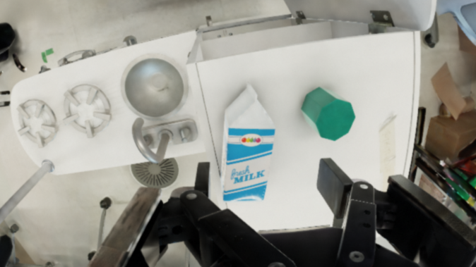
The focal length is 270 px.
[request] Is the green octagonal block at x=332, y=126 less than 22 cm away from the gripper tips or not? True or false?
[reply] True
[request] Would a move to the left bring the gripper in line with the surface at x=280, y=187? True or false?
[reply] False
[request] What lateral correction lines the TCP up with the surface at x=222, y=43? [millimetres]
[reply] 21 mm left
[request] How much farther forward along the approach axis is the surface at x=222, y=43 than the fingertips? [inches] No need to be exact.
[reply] 12 in
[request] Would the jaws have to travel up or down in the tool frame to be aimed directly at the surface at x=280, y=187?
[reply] Down
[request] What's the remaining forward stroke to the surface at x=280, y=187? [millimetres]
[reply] 104 mm
